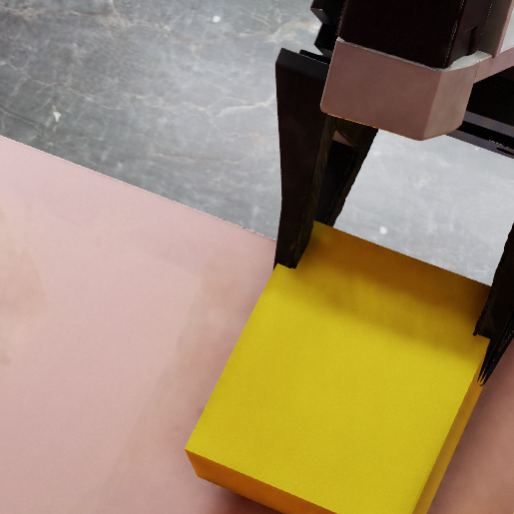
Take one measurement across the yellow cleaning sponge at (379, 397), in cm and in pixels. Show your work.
True size ≈ 7.3 cm
Endpoints: (240, 335), (462, 434)
Size in the image = √((462 - 240)² + (434 - 335)²) = 243 px
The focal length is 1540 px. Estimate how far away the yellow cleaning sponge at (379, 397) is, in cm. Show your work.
Depth = focal length · true size / size in the image = 1540 · 7.3 / 243 = 46.3 cm
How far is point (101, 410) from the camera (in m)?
0.502
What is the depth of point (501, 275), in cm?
45.6
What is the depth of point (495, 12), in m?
0.399
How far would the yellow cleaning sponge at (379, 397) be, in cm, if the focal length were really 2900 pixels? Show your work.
Depth = focal length · true size / size in the image = 2900 · 7.3 / 243 = 87.1 cm
